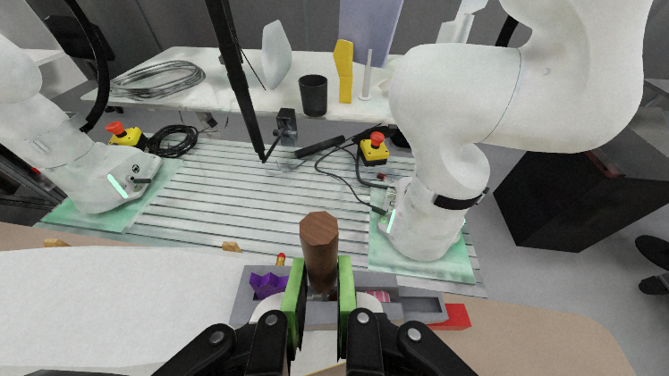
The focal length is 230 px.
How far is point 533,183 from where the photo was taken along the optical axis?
1278 millimetres

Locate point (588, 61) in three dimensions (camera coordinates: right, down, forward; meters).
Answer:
(0.220, -0.110, 0.197)

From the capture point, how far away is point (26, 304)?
187 mm

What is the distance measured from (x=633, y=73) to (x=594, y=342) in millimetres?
325

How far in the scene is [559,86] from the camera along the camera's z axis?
21.9 cm

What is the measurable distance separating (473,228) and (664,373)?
0.88m

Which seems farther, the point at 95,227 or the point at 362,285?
the point at 95,227

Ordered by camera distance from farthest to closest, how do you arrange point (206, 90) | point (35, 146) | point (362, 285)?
1. point (206, 90)
2. point (35, 146)
3. point (362, 285)

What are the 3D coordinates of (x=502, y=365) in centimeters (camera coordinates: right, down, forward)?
(20.6, 21.9, 28.0)

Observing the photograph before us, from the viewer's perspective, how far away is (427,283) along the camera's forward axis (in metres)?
0.49

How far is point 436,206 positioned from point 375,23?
578 mm

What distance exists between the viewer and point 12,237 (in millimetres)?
388

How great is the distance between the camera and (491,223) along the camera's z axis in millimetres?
1467

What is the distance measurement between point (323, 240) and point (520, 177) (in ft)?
5.64

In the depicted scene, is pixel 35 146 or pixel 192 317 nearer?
pixel 192 317

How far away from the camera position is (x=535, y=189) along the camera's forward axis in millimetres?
1262

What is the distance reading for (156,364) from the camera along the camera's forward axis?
0.17m
